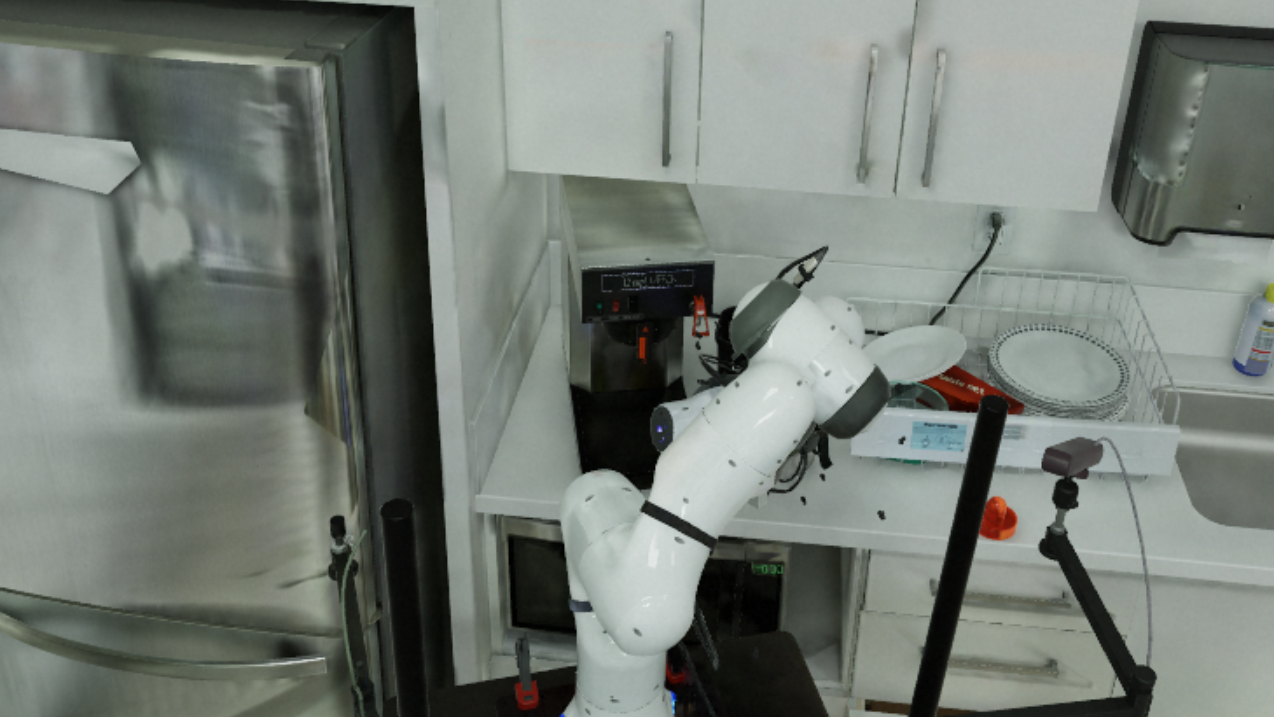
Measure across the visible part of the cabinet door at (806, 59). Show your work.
Real size ≈ 33.7 cm
Edges: (702, 51), (908, 67)
Size in pixels = sqrt((908 - 702)^2 + (67 - 51)^2) = 207 px
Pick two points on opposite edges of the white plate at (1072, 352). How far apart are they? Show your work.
Real size ≈ 26.3 cm
Edges: (991, 347), (1130, 382)
Size in pixels = sqrt((1130 - 991)^2 + (382 - 347)^2) = 143 px
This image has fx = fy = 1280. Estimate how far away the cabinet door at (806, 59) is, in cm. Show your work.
Depth = focal length * real size / size in pixels = 1280 * 33.7 / 207 = 208.4 cm
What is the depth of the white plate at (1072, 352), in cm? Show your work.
Depth = focal length * real size / size in pixels = 1280 * 26.3 / 143 = 235.4 cm
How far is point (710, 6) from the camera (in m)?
2.073
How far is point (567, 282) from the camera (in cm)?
234.2
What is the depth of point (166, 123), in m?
1.676
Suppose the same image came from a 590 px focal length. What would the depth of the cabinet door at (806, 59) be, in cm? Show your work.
Depth = focal length * real size / size in pixels = 590 * 33.7 / 207 = 96.1 cm
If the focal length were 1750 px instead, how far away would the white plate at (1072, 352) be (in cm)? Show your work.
Depth = focal length * real size / size in pixels = 1750 * 26.3 / 143 = 321.9 cm
